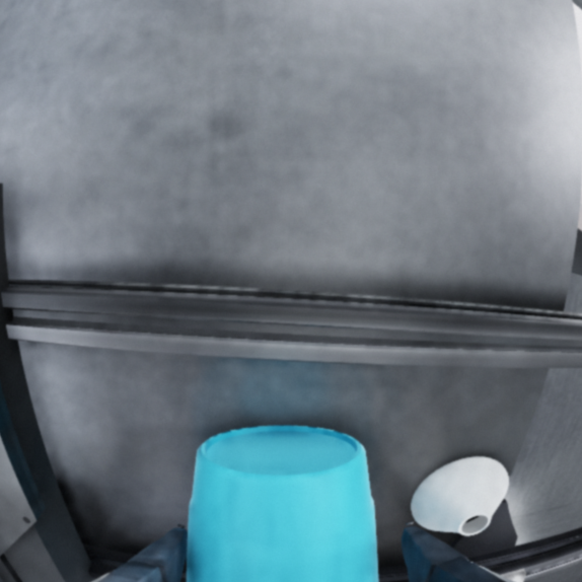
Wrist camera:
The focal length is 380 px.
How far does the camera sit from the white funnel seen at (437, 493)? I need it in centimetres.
~15.2 centimetres

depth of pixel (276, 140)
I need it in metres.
~0.124 metres

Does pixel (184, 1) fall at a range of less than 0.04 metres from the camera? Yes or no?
No

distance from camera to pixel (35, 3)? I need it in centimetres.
~10.3 centimetres

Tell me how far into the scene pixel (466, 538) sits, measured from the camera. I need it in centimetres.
~17.0 centimetres

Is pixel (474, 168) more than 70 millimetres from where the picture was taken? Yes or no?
Yes

